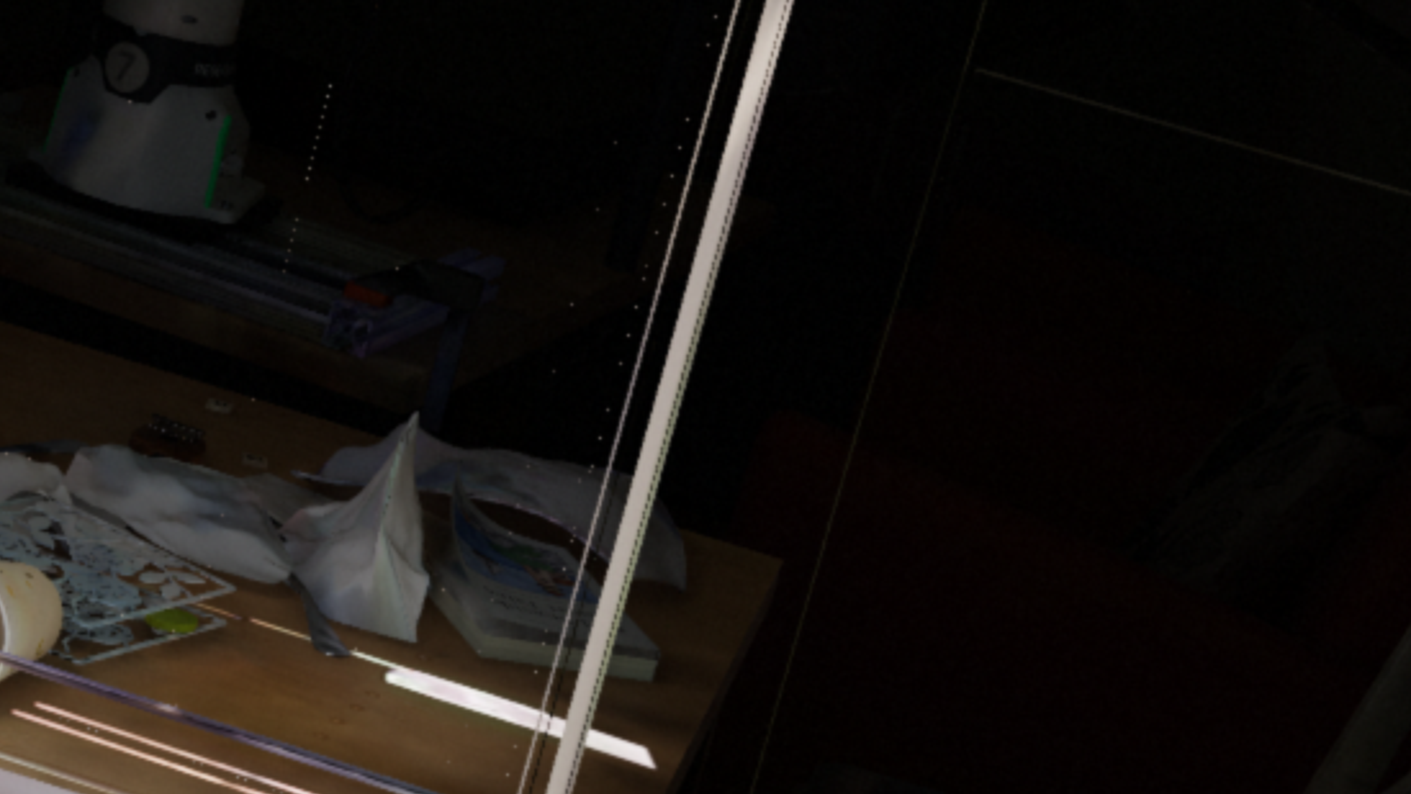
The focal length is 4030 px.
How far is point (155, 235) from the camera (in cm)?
326.0
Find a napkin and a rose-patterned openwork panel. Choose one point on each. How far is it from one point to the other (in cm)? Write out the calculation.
Napkin: at (230, 510), depth ≈ 263.5 cm
Rose-patterned openwork panel: at (19, 530), depth ≈ 251.7 cm
Offset in the image plane ≈ 12.4 cm
Depth offset = 263.5 − 251.7 = 11.8 cm
Distance = √(offset in the image plane² + depth offset²) = √(12.4² + 11.8²) = 17.1 cm
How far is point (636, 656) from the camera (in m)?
2.616
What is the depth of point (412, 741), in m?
2.392
